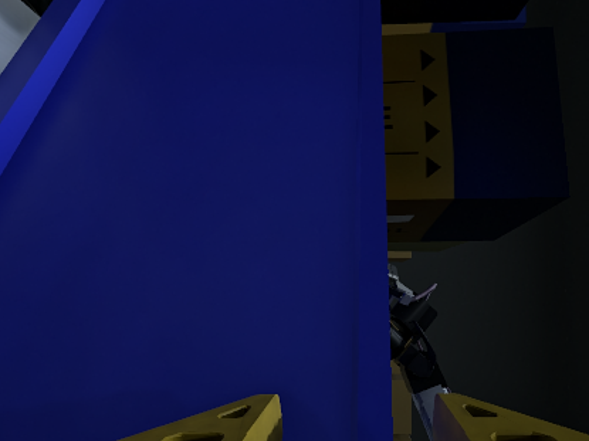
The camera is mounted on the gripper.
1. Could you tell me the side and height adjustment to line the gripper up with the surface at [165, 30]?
Left: 0.126 m, up: 0.123 m.
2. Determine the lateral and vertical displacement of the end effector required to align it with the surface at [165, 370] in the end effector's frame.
Left: 0.069 m, down: 0.016 m.
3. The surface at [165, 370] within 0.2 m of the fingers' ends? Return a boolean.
True
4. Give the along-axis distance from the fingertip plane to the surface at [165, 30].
0.197 m.
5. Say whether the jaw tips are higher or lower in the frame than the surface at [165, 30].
Lower.
